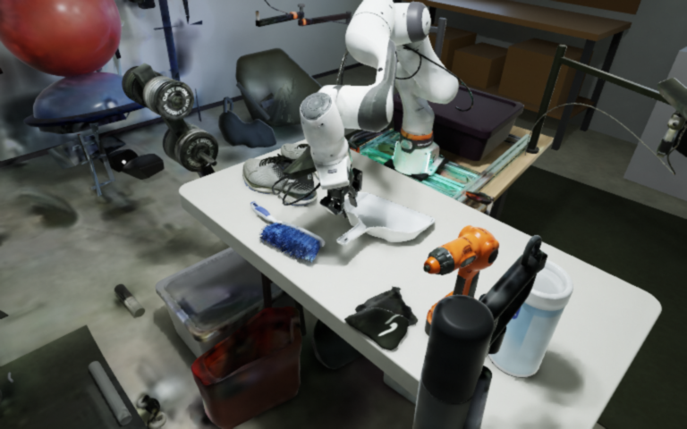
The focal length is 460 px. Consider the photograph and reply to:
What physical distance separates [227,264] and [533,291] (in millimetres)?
1516

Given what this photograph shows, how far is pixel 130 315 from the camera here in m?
2.121

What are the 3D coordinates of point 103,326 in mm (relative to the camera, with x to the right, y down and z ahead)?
(-1074, 502, 2063)

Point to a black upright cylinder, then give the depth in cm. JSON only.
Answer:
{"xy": [443, 380], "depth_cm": 64.3}

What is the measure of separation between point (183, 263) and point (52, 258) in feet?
2.252

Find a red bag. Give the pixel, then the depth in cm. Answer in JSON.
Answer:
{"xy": [224, 381], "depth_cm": 153.1}

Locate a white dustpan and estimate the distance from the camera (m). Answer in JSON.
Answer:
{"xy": [391, 215], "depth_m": 1.332}

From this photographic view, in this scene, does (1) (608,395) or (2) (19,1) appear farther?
(2) (19,1)

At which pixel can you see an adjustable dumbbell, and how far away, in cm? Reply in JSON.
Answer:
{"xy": [173, 106], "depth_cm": 151.4}

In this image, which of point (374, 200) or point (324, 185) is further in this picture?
point (374, 200)

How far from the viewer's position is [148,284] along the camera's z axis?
229.3 cm

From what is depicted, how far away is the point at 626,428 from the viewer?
5.742 ft

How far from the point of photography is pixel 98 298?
220.0 centimetres

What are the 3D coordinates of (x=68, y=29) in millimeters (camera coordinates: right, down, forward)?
(-1280, -864, 2148)

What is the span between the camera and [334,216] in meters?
1.322

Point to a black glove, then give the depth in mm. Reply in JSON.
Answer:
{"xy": [394, 327], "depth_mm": 961}

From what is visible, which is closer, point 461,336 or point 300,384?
point 461,336

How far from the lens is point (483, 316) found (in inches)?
23.84

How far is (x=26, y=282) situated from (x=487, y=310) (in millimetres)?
2417

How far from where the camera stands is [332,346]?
6.032 feet

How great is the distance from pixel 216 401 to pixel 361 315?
85.0 cm

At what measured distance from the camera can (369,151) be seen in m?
1.878
